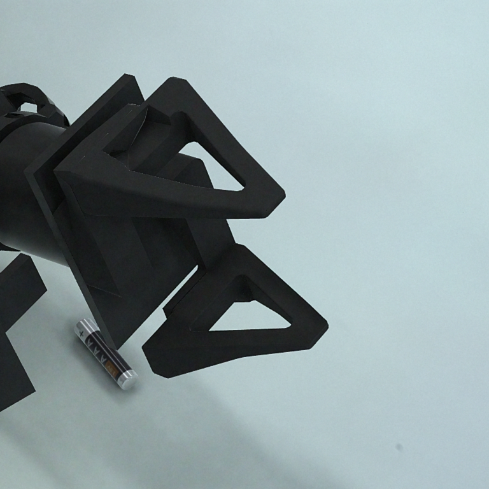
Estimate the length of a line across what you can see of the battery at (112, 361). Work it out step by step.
Actual span: about 4.4 cm
Endpoints: (79, 321), (133, 385)
Span in the image = sqrt((133 - 79)^2 + (385 - 321)^2) = 84 px
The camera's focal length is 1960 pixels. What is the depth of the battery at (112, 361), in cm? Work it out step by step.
Distance = focal length * actual span / span in the image = 1960 * 4.4 / 84 = 102.7 cm
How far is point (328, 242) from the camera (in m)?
1.040
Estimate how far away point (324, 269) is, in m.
1.030
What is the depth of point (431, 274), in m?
1.031
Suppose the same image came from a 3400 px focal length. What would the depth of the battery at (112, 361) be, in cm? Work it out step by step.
Distance = focal length * actual span / span in the image = 3400 * 4.4 / 84 = 178.1 cm
